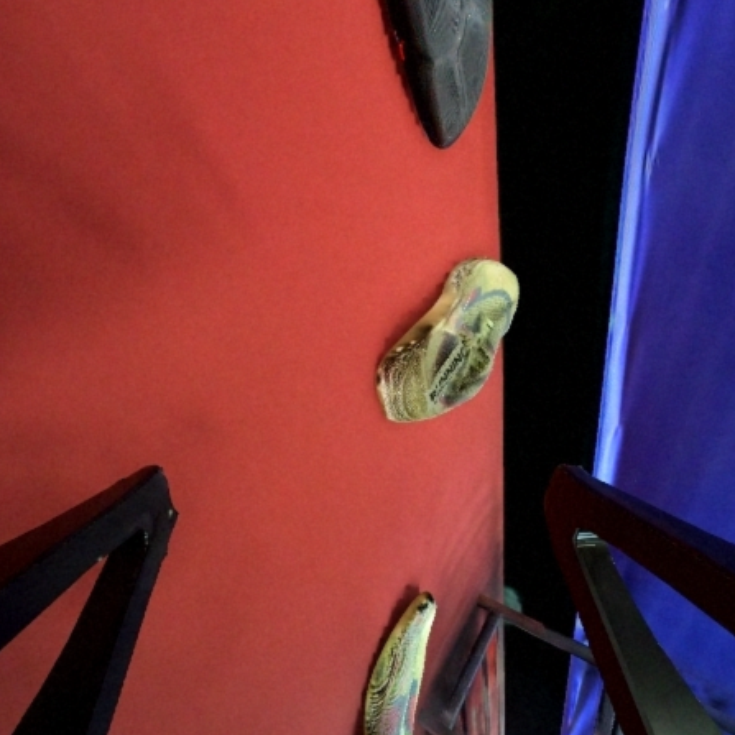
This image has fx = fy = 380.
how far till the fingertips are even with the yellow sneaker at (x=413, y=374) Roughly 7.8 inches ahead of the tips.
The gripper must shift which way to line up with the upturned dark grey sneaker at (x=441, y=68), left or right? Right, judging by the image.
Would moving the gripper 8 inches in its pointing direction leave it still before the upturned dark grey sneaker at (x=441, y=68)? yep
Exercise: find the lateral displacement from the fingertips to the yellow sneaker at (x=413, y=374). That's 2.2 inches right.
